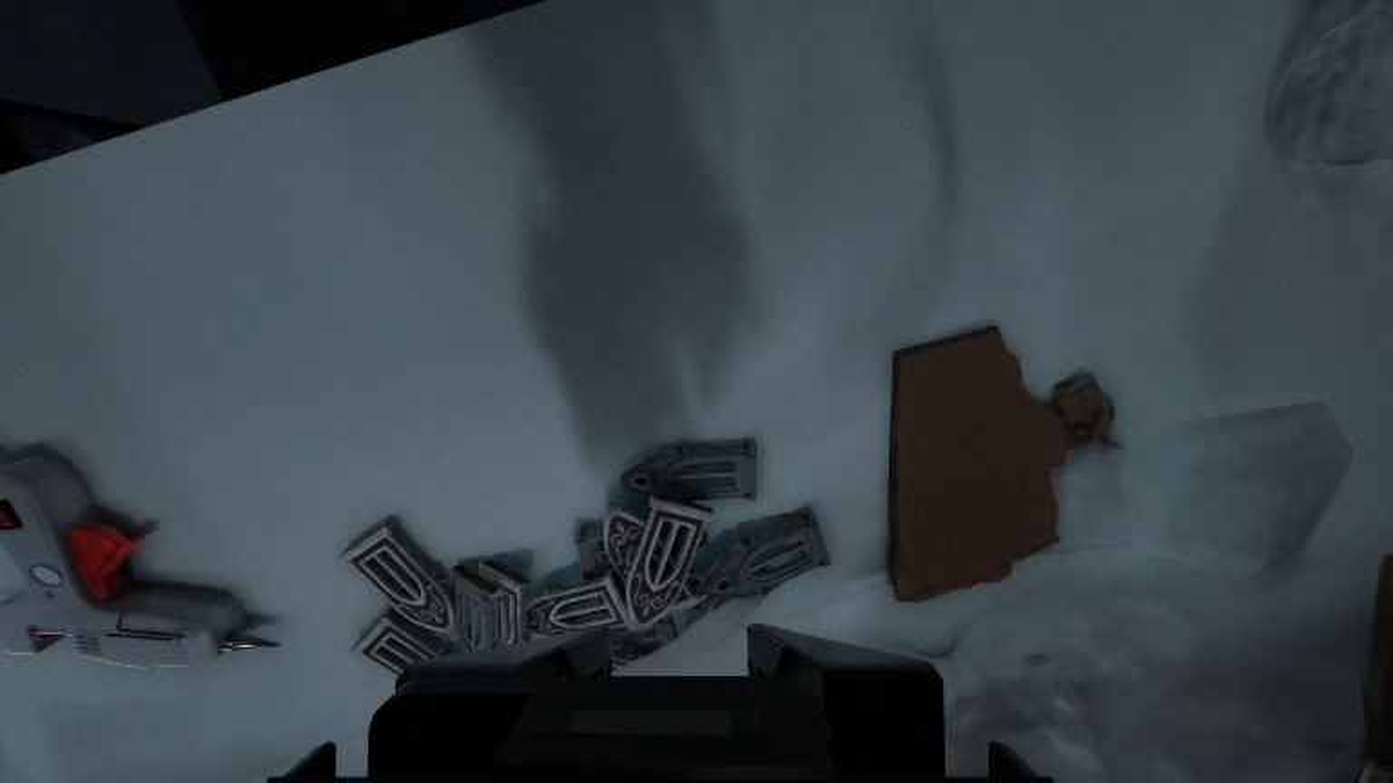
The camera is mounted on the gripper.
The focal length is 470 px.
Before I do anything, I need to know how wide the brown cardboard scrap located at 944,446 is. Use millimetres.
107 millimetres
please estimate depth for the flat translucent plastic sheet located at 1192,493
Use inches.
10.9 inches
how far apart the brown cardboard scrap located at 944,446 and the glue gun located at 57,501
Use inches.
19.0 inches
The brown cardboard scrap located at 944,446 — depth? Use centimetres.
27.3 centimetres
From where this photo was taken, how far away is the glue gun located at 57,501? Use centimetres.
24.7 centimetres
